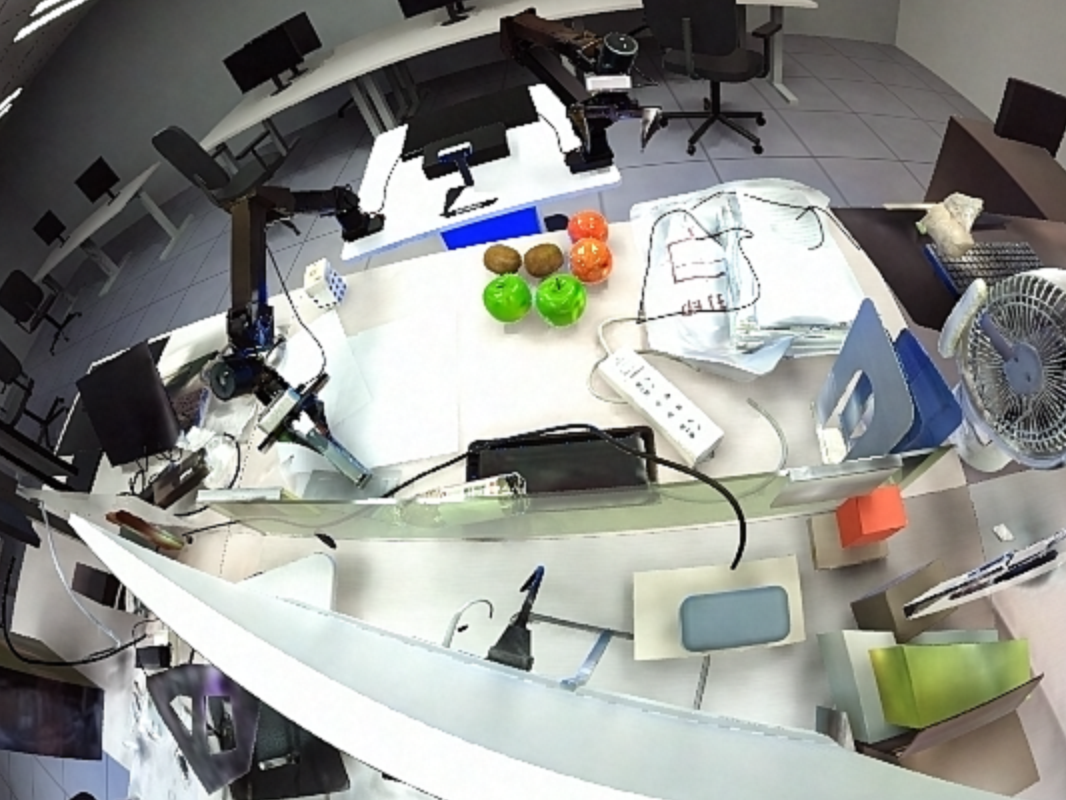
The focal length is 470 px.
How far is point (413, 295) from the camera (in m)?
0.896
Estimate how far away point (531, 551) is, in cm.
59.0
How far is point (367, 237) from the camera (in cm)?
106.5
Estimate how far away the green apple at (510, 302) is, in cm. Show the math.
Real span ≈ 8.3 cm
Edges: (494, 278), (521, 319)
Span in pixels = √((521 − 494)² + (319 − 278)²) = 49 px
Depth = focal length × real span / span in pixels = 470 × 8.3 / 49 = 79.6 cm
